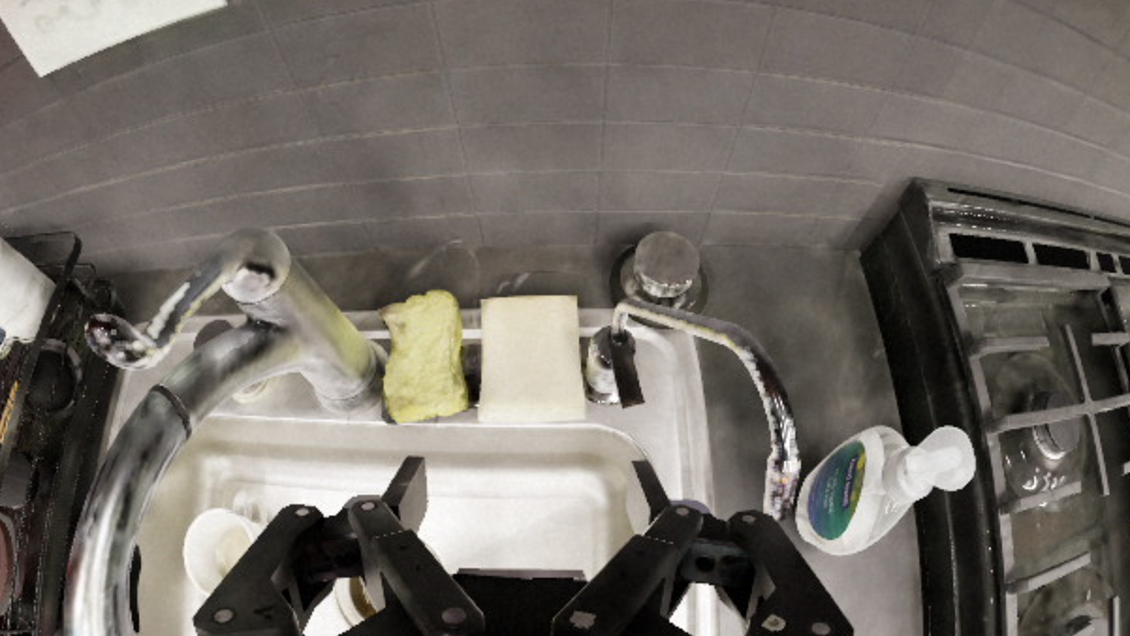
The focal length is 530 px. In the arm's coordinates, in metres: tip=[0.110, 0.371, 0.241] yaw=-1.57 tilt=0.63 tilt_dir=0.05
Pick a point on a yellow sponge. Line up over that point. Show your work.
Yellow sponge: at (412, 367)
Going straight down, the gripper lands at: (545, 531)
Gap right in the picture ≈ -0.096 m
Gap up in the picture ≈ 0.109 m
Picture right, in the arm's axes = (cos(yaw), sin(yaw)) = (cos(-1.57), sin(-1.57)) = (0.001, -1.000)
Picture up, in the arm's axes = (-sin(yaw), cos(yaw)) = (1.000, 0.001)
Move = gap right * picture right + gap up * picture up = -0.096 * (0.001, -1.000) + 0.109 * (1.000, 0.001) = (0.109, 0.096) m
Goal = tip + move = (0.110, 0.371) + (0.109, 0.096) = (0.219, 0.467) m
Length of the move = sqrt(0.109^2 + 0.096^2) = 0.145 m
Lined up before moving (within 0.02 m)? 0.145 >= 0.02, so no
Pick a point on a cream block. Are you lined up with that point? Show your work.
Cream block: at (546, 384)
Going straight down, the gripper lands at: (545, 531)
Gap right in the picture ≈ 0.004 m
Gap up in the picture ≈ 0.091 m
Picture right, in the arm's axes = (cos(yaw), sin(yaw)) = (cos(-1.57), sin(-1.57)) = (0.001, -1.000)
Picture up, in the arm's axes = (-sin(yaw), cos(yaw)) = (1.000, 0.001)
Move = gap right * picture right + gap up * picture up = 0.004 * (0.001, -1.000) + 0.091 * (1.000, 0.001) = (0.091, -0.004) m
Goal = tip + move = (0.110, 0.371) + (0.091, -0.004) = (0.201, 0.367) m
Length of the move = sqrt(0.091^2 + (-0.004)^2) = 0.091 m
Lined up (within 0.02 m)? 0.091 >= 0.02, so no
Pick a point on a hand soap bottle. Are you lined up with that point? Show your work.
Hand soap bottle: at (847, 488)
Going straight down, the gripper lands at: (545, 531)
Gap right in the picture ≈ 0.193 m
Gap up in the picture ≈ -0.001 m
Picture right, in the arm's axes = (cos(yaw), sin(yaw)) = (cos(-1.57), sin(-1.57)) = (0.001, -1.000)
Picture up, in the arm's axes = (-sin(yaw), cos(yaw)) = (1.000, 0.001)
Move = gap right * picture right + gap up * picture up = 0.193 * (0.001, -1.000) + (-0.001) * (1.000, 0.001) = (-0.001, -0.193) m
Goal = tip + move = (0.110, 0.371) + (-0.001, -0.193) = (0.109, 0.178) m
Length of the move = sqrt((-0.001)^2 + (-0.193)^2) = 0.193 m
Lined up (within 0.02 m)? 0.193 >= 0.02, so no
